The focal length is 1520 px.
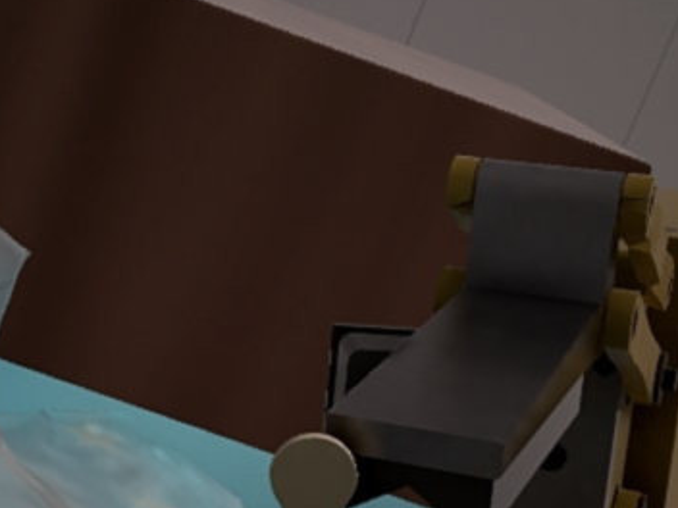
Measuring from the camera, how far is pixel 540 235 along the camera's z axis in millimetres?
246

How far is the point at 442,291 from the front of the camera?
0.828 feet

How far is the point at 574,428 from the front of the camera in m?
0.29

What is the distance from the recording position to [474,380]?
200mm

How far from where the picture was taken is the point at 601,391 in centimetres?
29.0

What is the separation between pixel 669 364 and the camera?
1.027ft

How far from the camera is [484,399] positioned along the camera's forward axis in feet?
0.63

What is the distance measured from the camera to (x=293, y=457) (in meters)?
0.18
